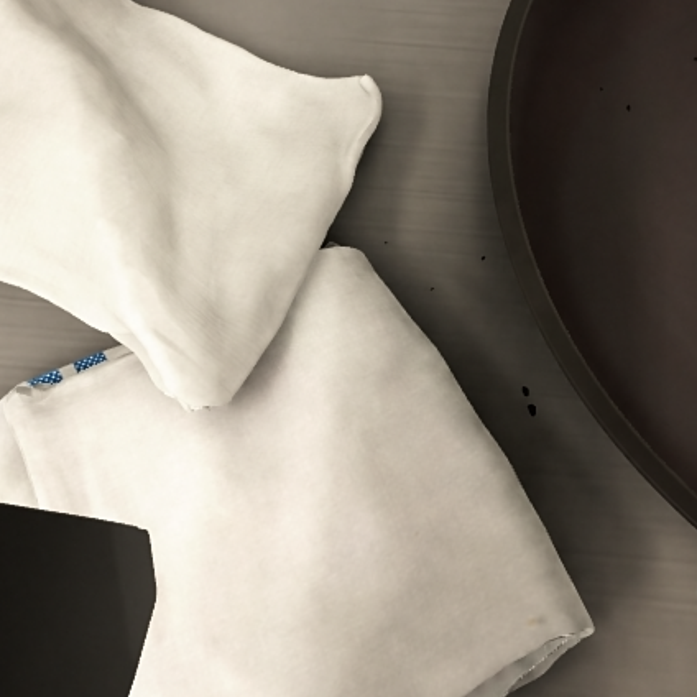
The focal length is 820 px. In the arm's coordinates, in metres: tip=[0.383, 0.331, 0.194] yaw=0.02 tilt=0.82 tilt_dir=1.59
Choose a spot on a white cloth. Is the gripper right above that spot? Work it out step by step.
White cloth: pixel (5, 99)
Spot straight below the gripper: (381, 602)
Offset right in the picture ≈ -0.118 m
Offset up in the picture ≈ 0.150 m
Picture right, in the arm's axes = (cos(yaw), sin(yaw)) = (cos(0.02), sin(0.02)) = (1.000, 0.020)
Picture up, in the arm's axes = (-sin(yaw), cos(yaw)) = (-0.020, 1.000)
Move = offset right × picture right + offset up × picture up = -0.118 × (1.000, 0.020) + 0.150 × (-0.020, 1.000) = (-0.121, 0.148) m
Goal = tip + move = (0.383, 0.331) + (-0.121, 0.148) = (0.262, 0.479) m
Length of the move = √((-0.121)² + 0.148²) = 0.191 m
Lined up (within 0.02 m)? 0.191 ≥ 0.02, so no
